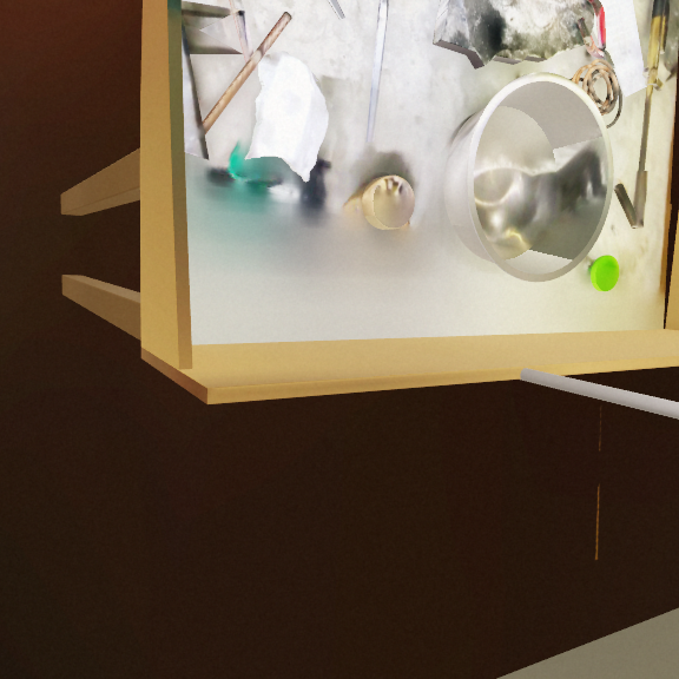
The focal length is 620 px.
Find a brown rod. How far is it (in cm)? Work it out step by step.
Pixel: (256, 60)
Edges: (204, 128), (289, 13)
Apparent size = sqrt((289 - 204)**2 + (128 - 13)**2) = 143 px
Real size ~ 15.0 cm
Depth = focal length * real size / apparent size = 620 * 15.0 / 143 = 65.0 cm
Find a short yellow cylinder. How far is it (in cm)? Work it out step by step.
Pixel: (389, 193)
Edges: (388, 175), (388, 229)
Apparent size = 229 - 175 = 54 px
Real size ~ 5.9 cm
Depth = focal length * real size / apparent size = 620 * 5.9 / 54 = 67.7 cm
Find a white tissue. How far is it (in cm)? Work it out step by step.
Pixel: (298, 94)
Edges: (284, 160), (298, 58)
Apparent size = sqrt((298 - 284)**2 + (160 - 58)**2) = 103 px
Real size ~ 10.5 cm
Depth = focal length * real size / apparent size = 620 * 10.5 / 103 = 63.2 cm
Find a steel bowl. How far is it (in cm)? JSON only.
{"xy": [556, 176], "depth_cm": 81.8}
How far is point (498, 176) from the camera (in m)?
0.796
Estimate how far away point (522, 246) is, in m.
0.813
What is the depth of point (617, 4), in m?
0.857
